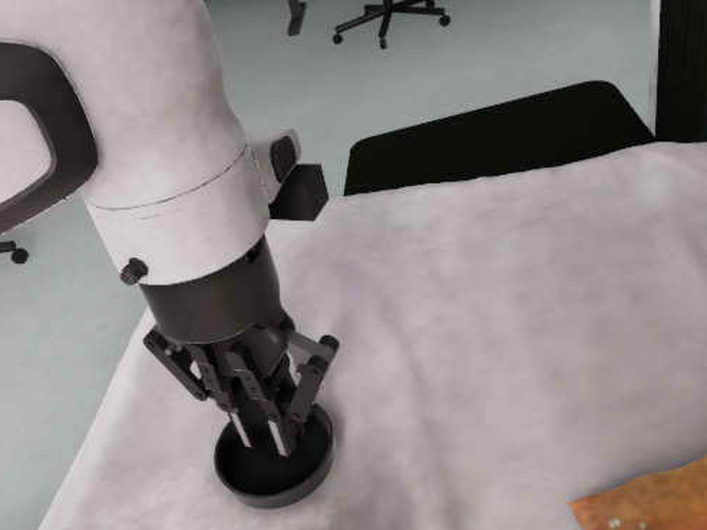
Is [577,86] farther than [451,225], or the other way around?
[577,86]

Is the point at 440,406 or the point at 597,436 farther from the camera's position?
the point at 440,406

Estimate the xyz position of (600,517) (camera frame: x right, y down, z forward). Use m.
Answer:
(0.130, 0.135, 0.370)

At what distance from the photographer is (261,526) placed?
40.7 cm

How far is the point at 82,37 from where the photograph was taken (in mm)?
235

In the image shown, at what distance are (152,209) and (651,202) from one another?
1.521ft

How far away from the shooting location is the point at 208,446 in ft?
1.52

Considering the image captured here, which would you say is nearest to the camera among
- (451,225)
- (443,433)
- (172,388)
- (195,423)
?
(443,433)

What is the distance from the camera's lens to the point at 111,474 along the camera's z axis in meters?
0.46

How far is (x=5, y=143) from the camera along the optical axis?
0.756 ft

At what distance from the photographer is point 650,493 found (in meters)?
0.37

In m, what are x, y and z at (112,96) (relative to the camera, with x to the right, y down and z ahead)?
(-0.098, -0.069, 0.249)

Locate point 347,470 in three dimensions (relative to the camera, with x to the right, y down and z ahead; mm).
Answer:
(-5, 131, 424)

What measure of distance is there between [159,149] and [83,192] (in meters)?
0.05

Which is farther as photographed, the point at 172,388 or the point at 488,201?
the point at 488,201

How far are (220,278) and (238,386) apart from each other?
0.13 m

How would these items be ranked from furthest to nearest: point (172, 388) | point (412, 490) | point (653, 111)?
point (653, 111) > point (172, 388) > point (412, 490)

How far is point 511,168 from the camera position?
1.22 metres

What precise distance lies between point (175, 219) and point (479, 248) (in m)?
0.35

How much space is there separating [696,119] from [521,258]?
2.780 feet

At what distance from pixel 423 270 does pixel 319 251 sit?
112mm

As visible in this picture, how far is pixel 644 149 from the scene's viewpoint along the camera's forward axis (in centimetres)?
65.5

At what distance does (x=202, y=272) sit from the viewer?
0.31 metres
